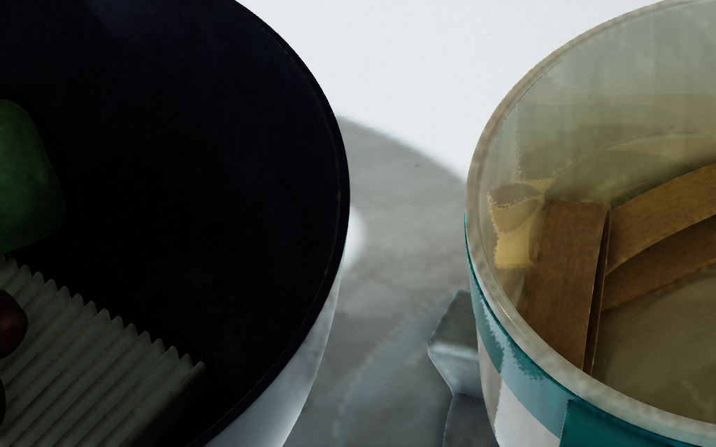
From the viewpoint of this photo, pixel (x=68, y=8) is 24.2 inches away.
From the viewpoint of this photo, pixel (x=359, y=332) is 25.4 inches away.
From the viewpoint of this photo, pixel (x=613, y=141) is 23.8 inches away.
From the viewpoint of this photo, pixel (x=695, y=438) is 19.9 inches away.
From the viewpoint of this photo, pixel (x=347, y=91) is 27.6 inches away.
